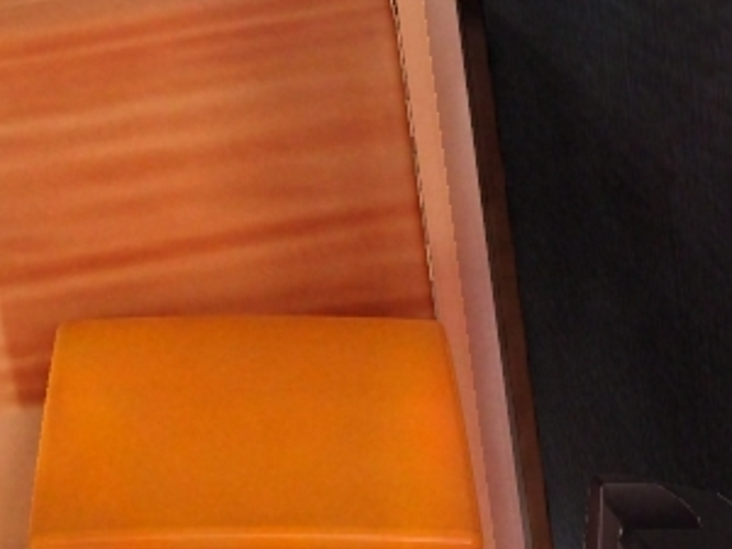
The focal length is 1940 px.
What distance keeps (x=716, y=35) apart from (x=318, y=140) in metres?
0.17

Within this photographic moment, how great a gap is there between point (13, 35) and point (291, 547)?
5.7 cm

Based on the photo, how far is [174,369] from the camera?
179 millimetres

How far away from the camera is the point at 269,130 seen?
7.35 inches

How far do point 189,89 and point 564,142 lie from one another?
14.37 inches

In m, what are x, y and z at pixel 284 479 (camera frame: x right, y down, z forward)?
(-0.007, 0.018, 0.166)

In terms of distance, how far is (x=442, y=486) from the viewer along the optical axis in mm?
167

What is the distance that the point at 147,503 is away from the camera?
0.16m

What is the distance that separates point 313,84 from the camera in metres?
0.19

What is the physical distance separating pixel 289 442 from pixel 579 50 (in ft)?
1.10

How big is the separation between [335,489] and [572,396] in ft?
1.50

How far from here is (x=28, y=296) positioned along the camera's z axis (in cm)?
18.9

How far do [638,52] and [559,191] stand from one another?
0.516ft

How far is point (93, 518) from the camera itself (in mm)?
161

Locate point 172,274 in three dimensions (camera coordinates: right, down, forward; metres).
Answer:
(-0.019, 0.000, 0.189)

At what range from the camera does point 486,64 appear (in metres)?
0.69

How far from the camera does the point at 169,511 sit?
0.16 m

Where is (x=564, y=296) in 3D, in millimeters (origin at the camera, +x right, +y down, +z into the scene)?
(60, 7, 595)
